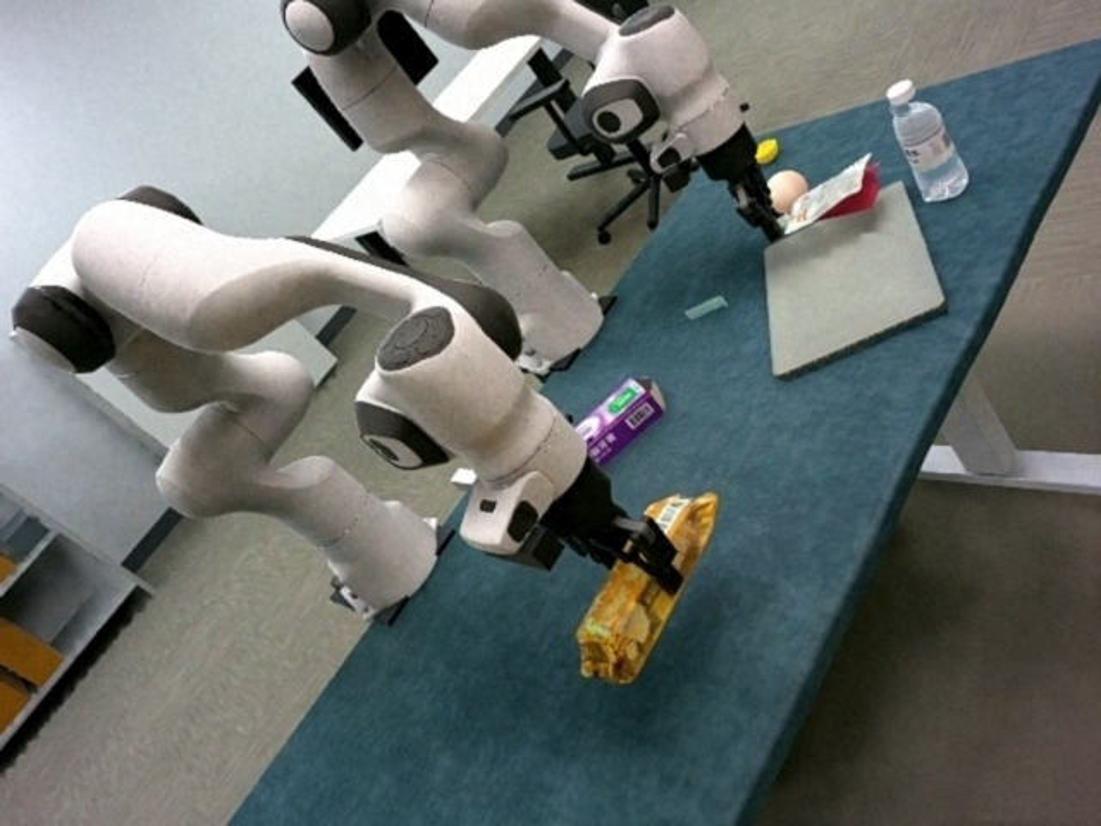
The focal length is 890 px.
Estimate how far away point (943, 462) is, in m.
1.785
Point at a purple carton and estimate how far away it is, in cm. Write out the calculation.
Position in the image: (647, 401)
Opposite edges: (605, 400), (637, 437)
Apparent size = sqrt((637 - 605)^2 + (437 - 400)^2) = 49 px
Actual size: about 7.0 cm
Distance = focal length * actual size / apparent size = 890 * 7.0 / 49 = 127.1 cm
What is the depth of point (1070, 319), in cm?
186.9
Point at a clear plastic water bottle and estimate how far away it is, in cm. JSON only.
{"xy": [947, 172], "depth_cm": 111.5}
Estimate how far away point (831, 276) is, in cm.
116.3
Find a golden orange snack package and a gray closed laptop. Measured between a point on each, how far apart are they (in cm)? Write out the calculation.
Golden orange snack package: at (618, 637), depth: about 78.7 cm
Gray closed laptop: at (876, 272), depth: about 110.9 cm
Gap across the image: about 51.2 cm
Depth gap = 110.9 - 78.7 = 32.2 cm
Straight-line distance = sqrt(gap across the image^2 + depth gap^2) = sqrt(51.2^2 + 32.2^2) = 60.5 cm
